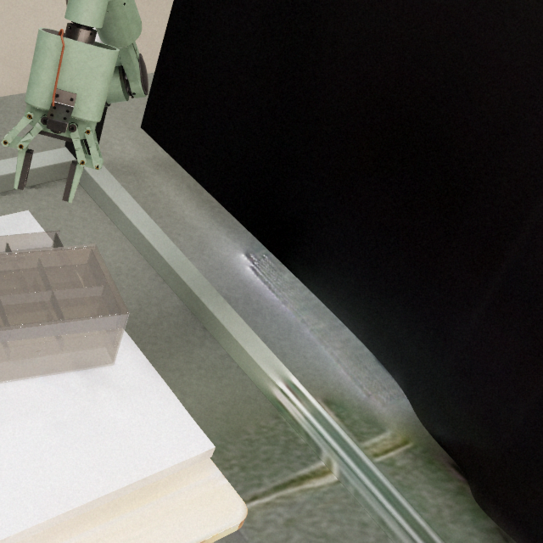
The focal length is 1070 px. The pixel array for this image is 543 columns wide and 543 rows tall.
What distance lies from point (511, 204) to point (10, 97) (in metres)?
1.518

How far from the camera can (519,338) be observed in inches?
81.00

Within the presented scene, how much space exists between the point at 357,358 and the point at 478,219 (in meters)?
0.598

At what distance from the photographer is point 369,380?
2519 millimetres

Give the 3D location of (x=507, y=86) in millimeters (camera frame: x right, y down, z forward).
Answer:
(438, -342, 1987)

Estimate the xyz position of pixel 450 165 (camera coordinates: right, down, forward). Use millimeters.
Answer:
(355, -209, 2122)

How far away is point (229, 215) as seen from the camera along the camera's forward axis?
9.283 feet

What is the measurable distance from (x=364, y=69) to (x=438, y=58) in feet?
0.600

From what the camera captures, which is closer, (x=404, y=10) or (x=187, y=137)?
(x=404, y=10)

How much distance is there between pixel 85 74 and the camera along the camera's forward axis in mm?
1312

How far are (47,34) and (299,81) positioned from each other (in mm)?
1134

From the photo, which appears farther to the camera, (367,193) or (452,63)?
(367,193)

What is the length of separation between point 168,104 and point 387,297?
796mm

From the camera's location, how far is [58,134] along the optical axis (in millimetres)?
1343

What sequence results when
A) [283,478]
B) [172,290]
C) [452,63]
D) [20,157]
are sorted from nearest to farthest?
[20,157], [452,63], [283,478], [172,290]

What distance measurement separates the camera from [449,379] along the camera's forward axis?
7.277 feet

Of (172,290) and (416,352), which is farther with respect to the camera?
(172,290)

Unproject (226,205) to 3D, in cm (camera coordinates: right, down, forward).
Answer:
(-11.3, -16.4, 267.1)

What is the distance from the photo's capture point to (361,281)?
2.401 m

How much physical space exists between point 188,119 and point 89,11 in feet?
4.554

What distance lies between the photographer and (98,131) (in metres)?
2.694

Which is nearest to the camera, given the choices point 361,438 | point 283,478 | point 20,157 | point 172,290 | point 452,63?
point 20,157

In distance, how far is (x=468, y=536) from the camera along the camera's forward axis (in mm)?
2256
